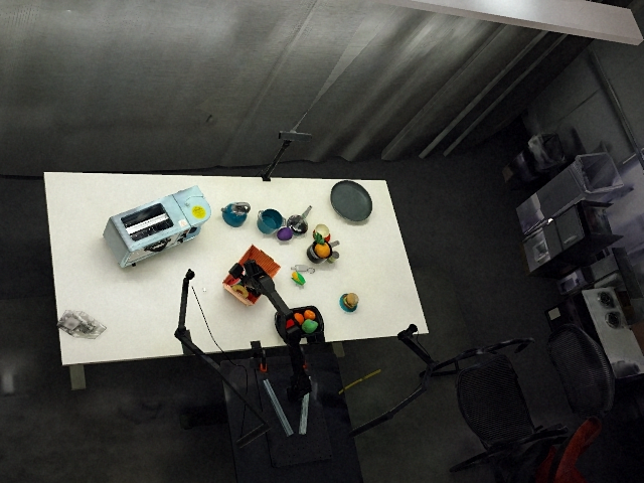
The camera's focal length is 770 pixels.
From this vantage point, how far off is the spot at (176, 389)?
Answer:
4.11 metres
From this vantage point, how far off is the teal pot at (272, 216)?
Answer:
3.90 metres
From this vantage point, how far off is the black pot at (311, 255)?
Answer:
3.84 metres
